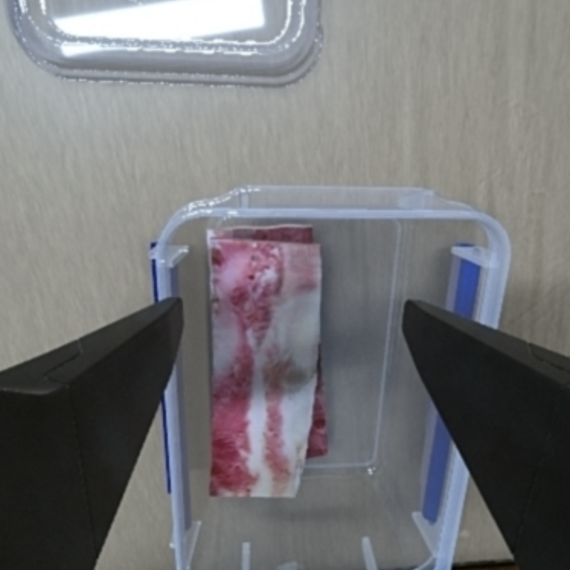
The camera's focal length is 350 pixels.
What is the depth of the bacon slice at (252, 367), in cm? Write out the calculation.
Actual size ≈ 5.6 cm
Edge pixels: (212, 367), (316, 367)
Size in pixels = 316 − 212 = 104 px
Distance = focal length × actual size / size in pixels = 350 × 5.6 / 104 = 18.8 cm
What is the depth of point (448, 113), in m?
0.185
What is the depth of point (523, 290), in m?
0.213
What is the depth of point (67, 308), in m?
0.200
